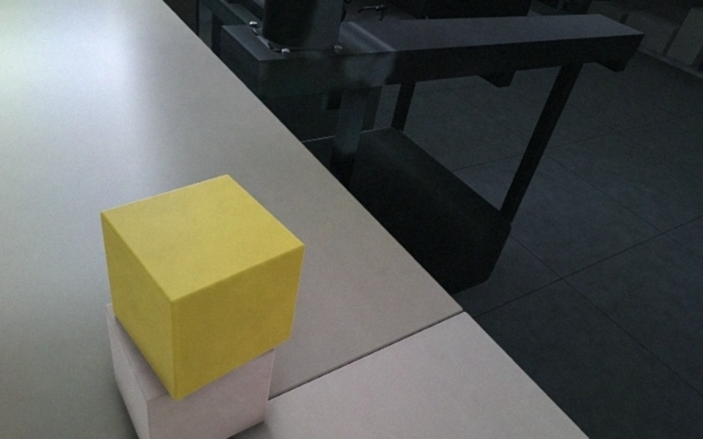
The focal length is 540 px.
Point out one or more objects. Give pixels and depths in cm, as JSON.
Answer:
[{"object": "yellow cube", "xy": [222, 306], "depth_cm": 20.7}]

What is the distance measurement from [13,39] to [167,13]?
20.9 cm

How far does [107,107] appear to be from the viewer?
51.6cm

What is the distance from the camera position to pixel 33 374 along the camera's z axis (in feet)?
0.938

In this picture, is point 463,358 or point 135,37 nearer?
point 463,358

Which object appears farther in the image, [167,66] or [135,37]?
[135,37]

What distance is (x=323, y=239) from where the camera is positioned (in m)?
0.417

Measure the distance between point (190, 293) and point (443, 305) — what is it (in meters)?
0.229

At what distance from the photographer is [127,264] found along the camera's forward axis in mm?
211

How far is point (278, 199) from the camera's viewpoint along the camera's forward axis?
44.7 cm

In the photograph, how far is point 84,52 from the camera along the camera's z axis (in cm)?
60.0

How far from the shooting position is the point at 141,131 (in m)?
0.493

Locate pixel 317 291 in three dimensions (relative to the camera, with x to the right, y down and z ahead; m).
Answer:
(-0.024, 0.050, 0.371)

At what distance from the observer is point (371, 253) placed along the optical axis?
1.355 feet

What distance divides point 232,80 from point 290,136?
0.131 meters

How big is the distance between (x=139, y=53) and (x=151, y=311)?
50.5 cm

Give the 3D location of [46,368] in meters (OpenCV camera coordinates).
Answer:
(-0.165, 0.080, 0.290)

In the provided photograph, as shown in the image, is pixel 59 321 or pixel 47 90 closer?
pixel 59 321
